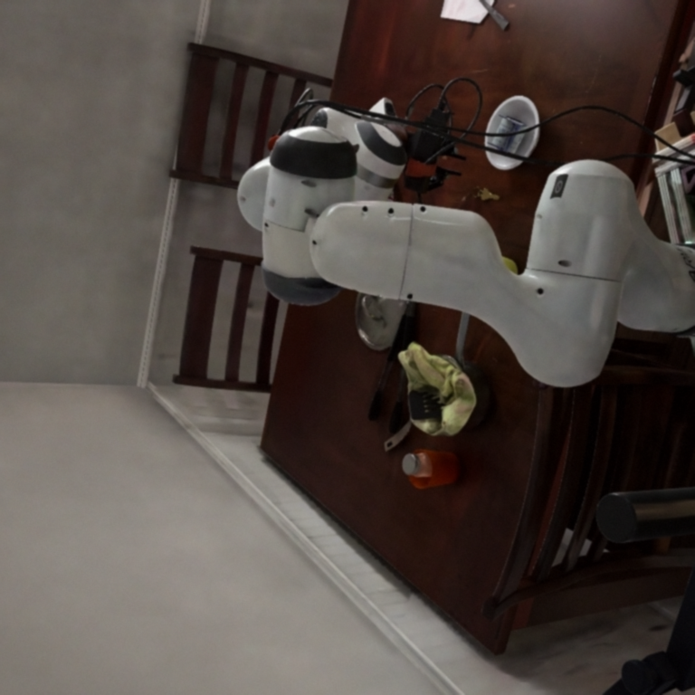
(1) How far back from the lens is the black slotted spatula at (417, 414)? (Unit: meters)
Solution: 1.56 m.
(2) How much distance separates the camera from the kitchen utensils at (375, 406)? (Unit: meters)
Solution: 1.82 m.
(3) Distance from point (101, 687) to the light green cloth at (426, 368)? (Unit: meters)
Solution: 0.79 m.
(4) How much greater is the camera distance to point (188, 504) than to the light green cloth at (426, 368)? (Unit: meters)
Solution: 0.35 m.
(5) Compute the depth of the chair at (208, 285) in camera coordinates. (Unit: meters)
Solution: 2.32 m.
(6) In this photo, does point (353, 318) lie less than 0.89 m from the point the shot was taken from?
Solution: No.
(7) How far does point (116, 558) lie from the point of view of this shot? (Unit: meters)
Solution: 1.59 m.
